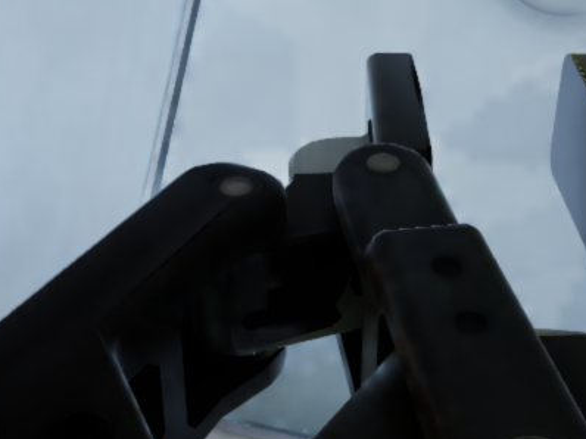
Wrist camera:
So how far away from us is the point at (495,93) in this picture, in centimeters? 40.9 cm.
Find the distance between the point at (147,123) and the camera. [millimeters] 430 mm.
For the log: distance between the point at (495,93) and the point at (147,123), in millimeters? 142 mm.
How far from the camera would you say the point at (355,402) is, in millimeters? 96 mm.
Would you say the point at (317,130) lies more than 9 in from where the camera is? Yes.
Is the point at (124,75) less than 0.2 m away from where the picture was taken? No.
